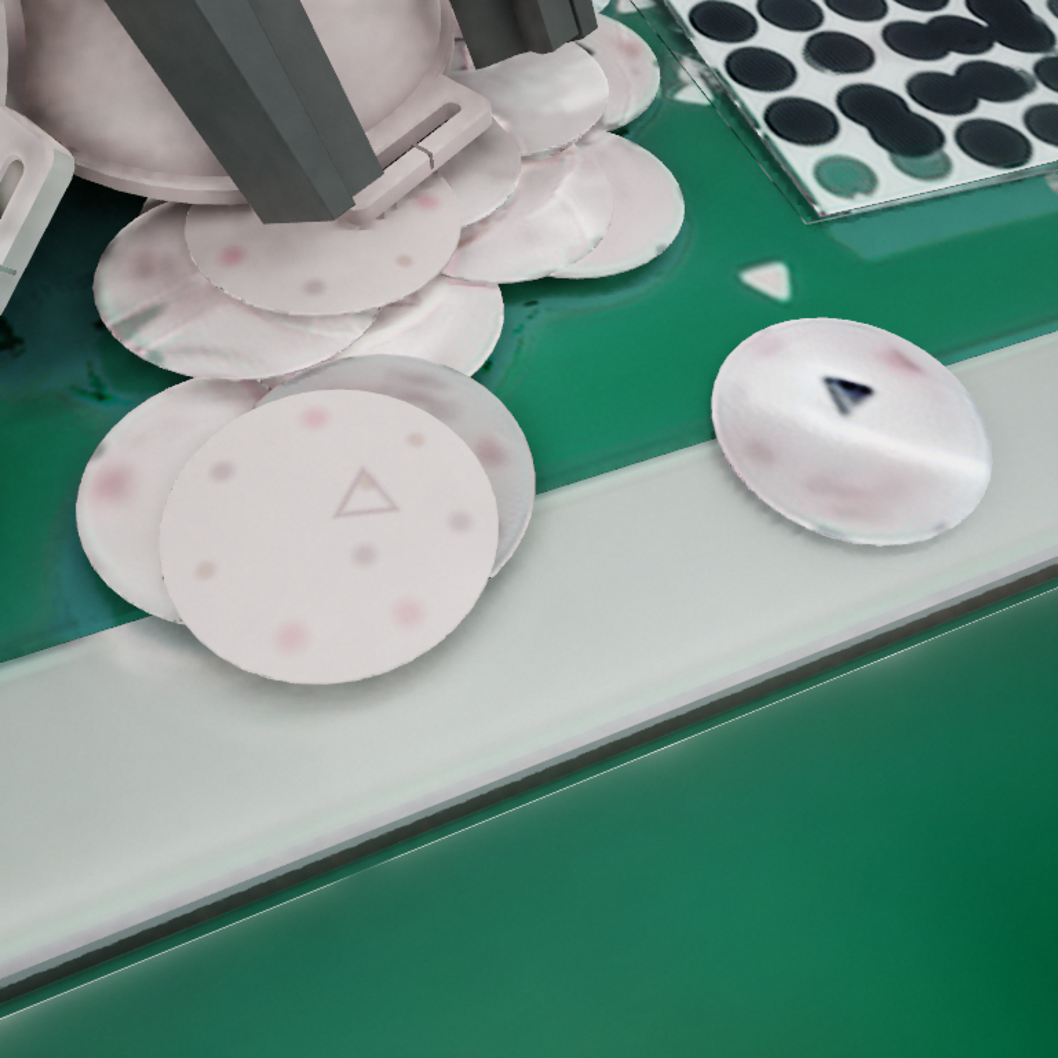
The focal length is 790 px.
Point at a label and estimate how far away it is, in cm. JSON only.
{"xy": [814, 422], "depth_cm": 14.1}
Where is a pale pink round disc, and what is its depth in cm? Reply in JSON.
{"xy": [307, 526], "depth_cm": 11.8}
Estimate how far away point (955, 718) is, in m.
0.124
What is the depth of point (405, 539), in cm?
11.9
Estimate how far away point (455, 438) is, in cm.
12.9
